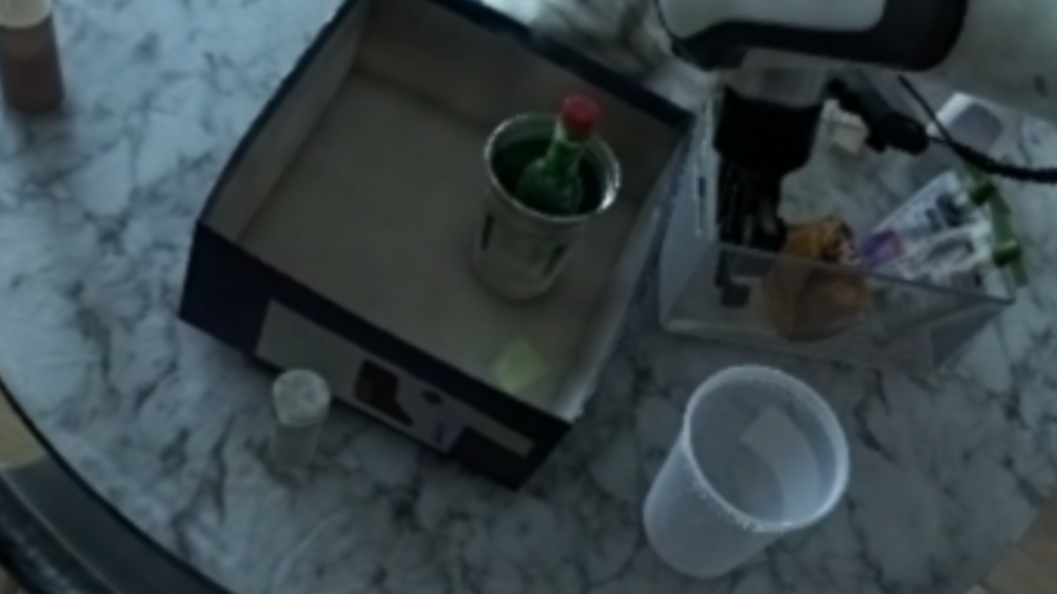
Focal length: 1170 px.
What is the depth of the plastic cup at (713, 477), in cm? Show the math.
Actual size ~ 15.9 cm
Edges: (643, 517), (832, 410)
Size in the image = sqrt((832 - 643)**2 + (517 - 410)**2) = 217 px
Depth = focal length * actual size / size in the image = 1170 * 15.9 / 217 = 85.7 cm
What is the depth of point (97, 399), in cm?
79.1
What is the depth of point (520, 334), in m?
0.905
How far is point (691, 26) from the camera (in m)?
0.669
